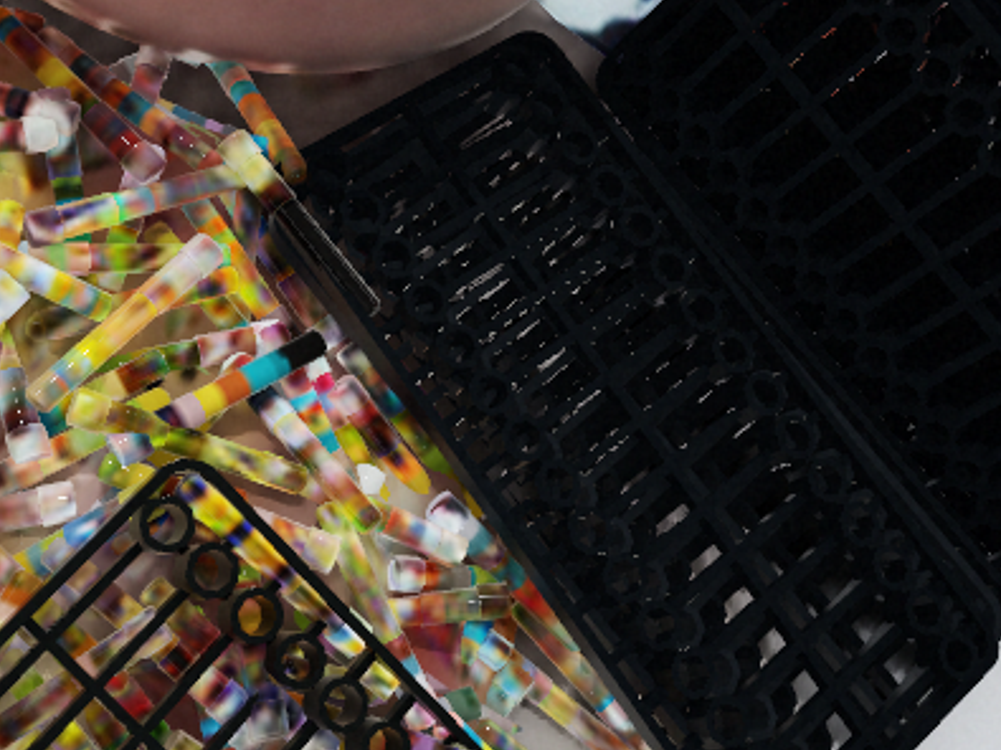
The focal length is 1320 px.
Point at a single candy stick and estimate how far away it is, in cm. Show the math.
Position in the image: (178, 277)
Edges: (30, 402), (215, 243)
Span in the image = sqrt((215 - 30)^2 + (402 - 243)^2) = 244 px
Real span ≈ 6.0 cm
Distance = focal length * real span / span in the image = 1320 * 6.0 / 244 = 32.5 cm
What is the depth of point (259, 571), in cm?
31.2
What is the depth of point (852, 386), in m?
0.428
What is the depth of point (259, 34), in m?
0.352
